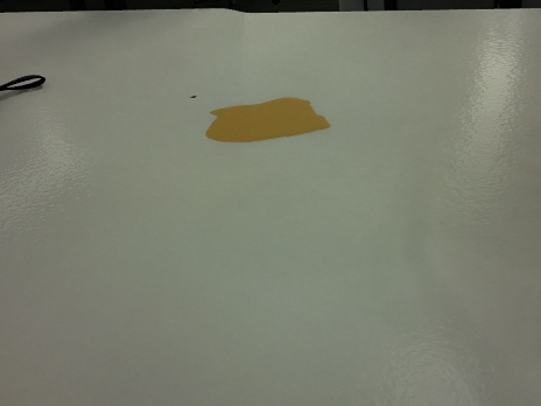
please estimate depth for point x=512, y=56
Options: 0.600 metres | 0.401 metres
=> 0.401 metres
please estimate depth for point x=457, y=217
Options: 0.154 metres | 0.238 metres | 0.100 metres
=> 0.238 metres
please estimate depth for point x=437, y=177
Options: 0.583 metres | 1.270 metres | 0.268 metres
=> 0.268 metres
